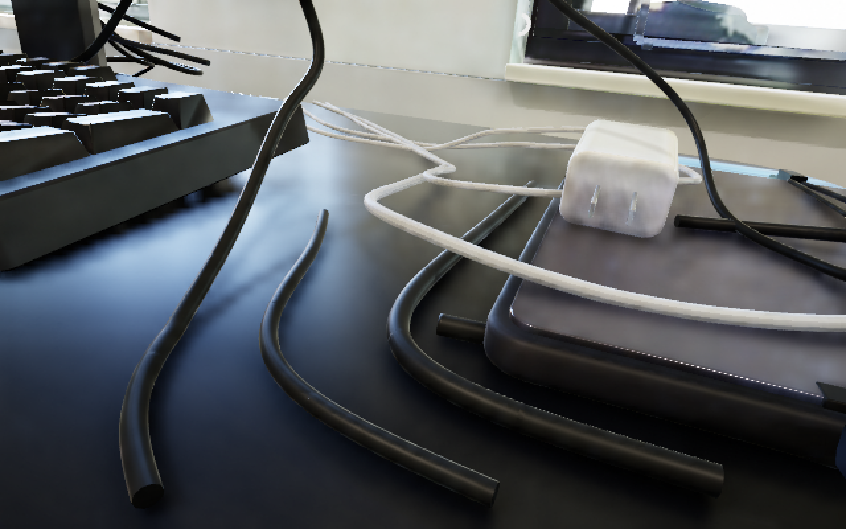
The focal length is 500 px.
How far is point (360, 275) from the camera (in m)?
0.16
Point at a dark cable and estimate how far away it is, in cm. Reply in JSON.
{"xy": [134, 421], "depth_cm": 8.8}
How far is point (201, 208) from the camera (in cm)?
20.6
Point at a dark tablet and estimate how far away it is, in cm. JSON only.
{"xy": [747, 388], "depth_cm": 10.4}
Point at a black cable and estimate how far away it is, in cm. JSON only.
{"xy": [611, 445], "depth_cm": 9.3}
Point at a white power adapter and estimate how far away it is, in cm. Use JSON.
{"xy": [619, 189], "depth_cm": 17.4}
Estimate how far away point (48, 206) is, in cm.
14.6
